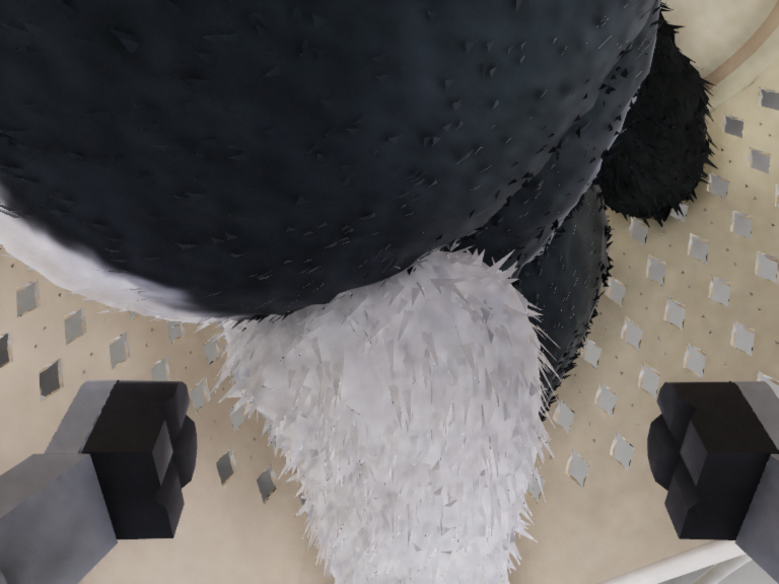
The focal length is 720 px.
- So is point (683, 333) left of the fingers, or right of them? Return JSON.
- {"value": "right"}
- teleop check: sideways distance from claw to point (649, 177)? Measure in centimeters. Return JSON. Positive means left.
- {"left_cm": -6.8}
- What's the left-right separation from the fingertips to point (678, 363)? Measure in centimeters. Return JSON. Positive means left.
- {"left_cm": -7.0}
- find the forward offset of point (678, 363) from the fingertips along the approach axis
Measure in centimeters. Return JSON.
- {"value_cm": 5.9}
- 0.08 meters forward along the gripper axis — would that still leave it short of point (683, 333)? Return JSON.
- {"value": false}
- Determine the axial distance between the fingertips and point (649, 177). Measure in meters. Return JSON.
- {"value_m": 0.100}
